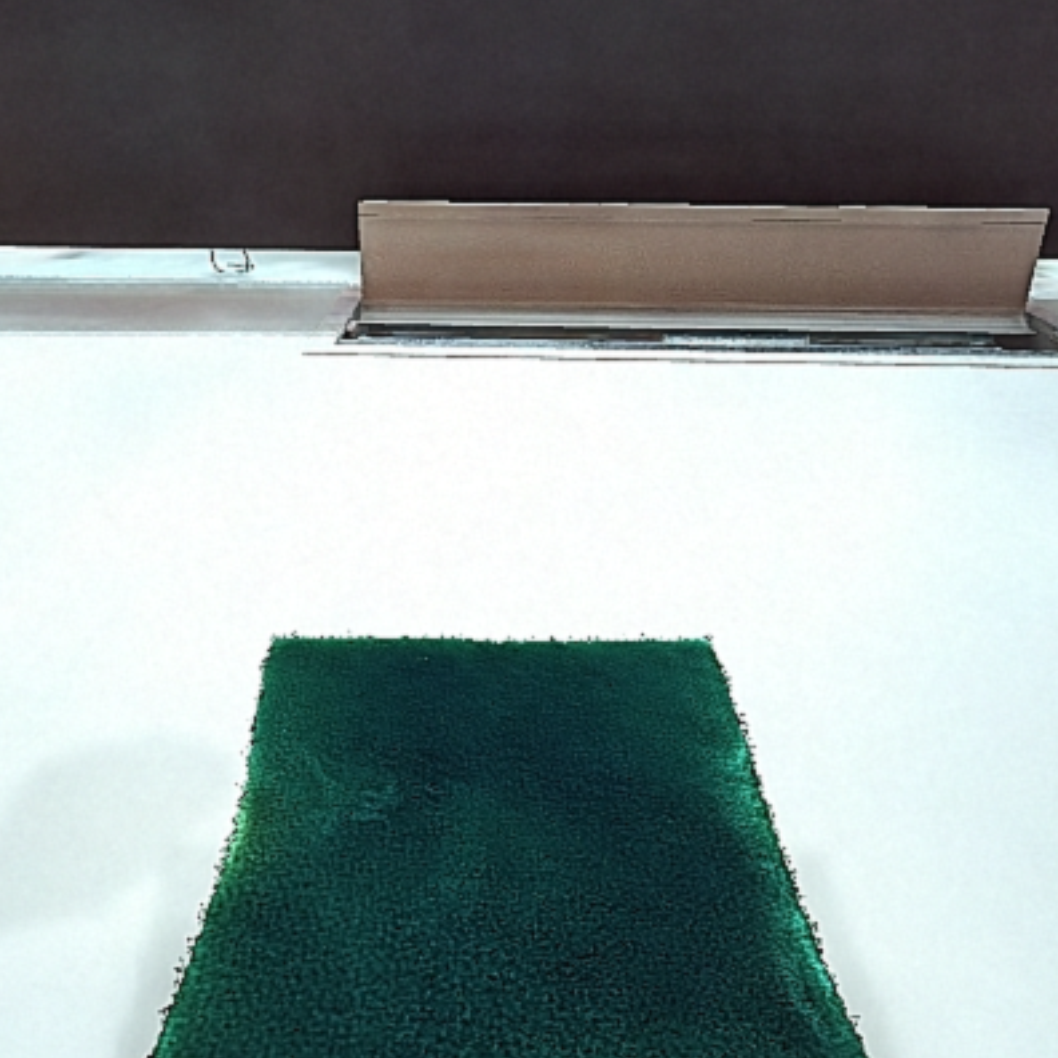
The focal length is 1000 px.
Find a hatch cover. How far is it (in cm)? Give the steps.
Position in the image: (837, 279)
Edge pixels: (361, 263), (1033, 272)
Size in pixels = √((1033 − 361)² + (272 − 263)²) = 672 px
Physical size ≈ 36.9 cm
Depth = focal length × physical size / size in pixels = 1000 × 36.9 / 672 = 54.9 cm
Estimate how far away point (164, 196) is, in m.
0.578
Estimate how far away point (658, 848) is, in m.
0.116
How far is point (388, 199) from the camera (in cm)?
57.4
